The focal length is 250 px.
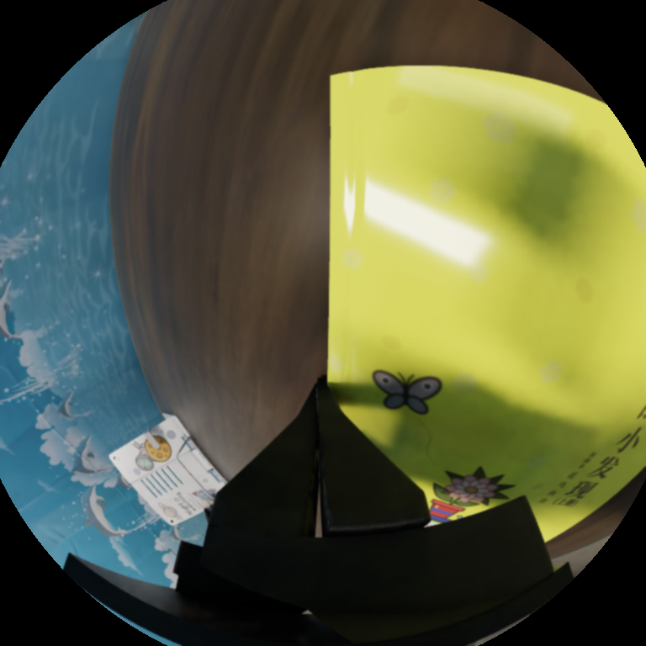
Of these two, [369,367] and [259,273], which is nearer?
[369,367]

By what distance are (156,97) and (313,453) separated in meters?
0.233

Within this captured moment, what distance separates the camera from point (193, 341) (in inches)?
6.87

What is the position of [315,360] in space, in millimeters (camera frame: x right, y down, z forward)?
(-3, 16, 107)

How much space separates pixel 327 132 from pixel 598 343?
0.103 m

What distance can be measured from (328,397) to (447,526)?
6.0 cm

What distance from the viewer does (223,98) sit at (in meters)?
0.074

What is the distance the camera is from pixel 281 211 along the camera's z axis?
8.5 cm

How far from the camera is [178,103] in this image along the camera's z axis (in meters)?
0.088

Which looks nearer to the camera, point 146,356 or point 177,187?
point 177,187

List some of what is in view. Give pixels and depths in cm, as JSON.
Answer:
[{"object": "white folding book stand", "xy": [143, 462], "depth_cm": 34.2}]

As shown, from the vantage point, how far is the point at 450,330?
0.063 m

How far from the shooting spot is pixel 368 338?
0.079 metres

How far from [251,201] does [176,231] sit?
0.076 m

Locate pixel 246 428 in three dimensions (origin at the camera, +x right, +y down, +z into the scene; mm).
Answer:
(-64, 88, 187)

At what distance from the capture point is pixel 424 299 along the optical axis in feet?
0.209

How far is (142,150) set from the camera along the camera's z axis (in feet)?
0.410

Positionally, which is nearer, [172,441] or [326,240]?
[326,240]
